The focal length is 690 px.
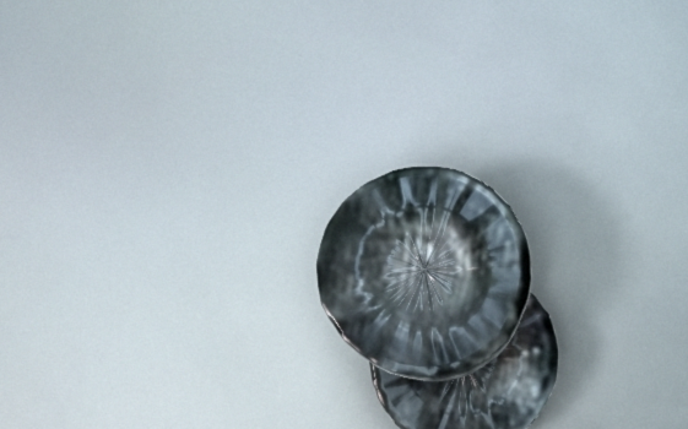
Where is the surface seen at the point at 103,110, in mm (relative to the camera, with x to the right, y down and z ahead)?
(-88, -38, 292)

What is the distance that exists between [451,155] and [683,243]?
9.4 cm

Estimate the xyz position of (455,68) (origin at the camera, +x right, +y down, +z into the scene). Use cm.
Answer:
(4.5, -5.6, 27.0)

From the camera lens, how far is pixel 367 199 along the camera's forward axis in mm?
224

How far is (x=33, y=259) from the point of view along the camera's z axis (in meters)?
0.29

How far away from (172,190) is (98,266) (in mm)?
40

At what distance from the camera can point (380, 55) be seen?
27.6 cm

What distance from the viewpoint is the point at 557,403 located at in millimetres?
242

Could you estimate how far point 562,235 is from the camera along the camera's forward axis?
0.25 meters

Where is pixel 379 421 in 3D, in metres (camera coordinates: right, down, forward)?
(0.014, 0.078, 0.253)

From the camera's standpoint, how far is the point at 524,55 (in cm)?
26.6

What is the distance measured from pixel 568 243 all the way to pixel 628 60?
0.07 meters

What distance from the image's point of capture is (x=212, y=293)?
27.3cm

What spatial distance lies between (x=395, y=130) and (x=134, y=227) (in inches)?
4.17

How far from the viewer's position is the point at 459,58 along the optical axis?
0.887 feet

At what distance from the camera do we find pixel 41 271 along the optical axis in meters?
0.29

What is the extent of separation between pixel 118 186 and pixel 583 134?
0.586ft
